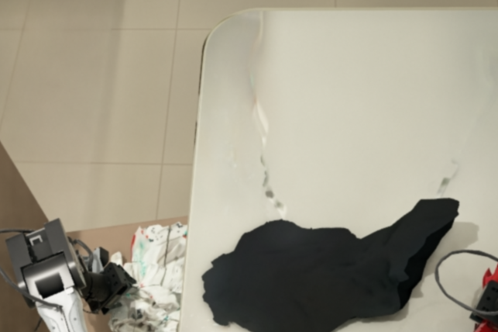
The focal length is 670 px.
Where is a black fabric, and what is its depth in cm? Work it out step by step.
Position in the image: (273, 292)
Endpoints: (203, 299), (424, 269)
Size in the image = √((424 − 203)² + (299 − 269)²) = 223 px
True size ≈ 40.1 cm
Distance = focal length × true size ÷ size in the image = 670 × 40.1 ÷ 223 = 120.5 cm
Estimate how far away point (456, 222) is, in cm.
127.7
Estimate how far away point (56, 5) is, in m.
2.645
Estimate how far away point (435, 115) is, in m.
1.381
